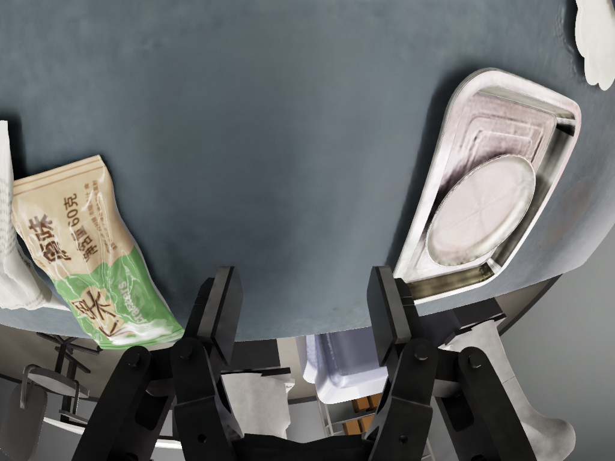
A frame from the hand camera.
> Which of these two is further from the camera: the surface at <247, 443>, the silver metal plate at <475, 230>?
The silver metal plate at <475, 230>.
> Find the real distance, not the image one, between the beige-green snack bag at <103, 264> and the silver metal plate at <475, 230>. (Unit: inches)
12.9 in.
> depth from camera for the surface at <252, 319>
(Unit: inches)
10.9 in.
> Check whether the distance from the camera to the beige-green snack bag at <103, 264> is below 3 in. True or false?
False.
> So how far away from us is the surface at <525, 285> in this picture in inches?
16.5 in.
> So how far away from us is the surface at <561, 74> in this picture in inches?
5.3 in.
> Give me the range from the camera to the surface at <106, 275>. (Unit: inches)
6.1 in.
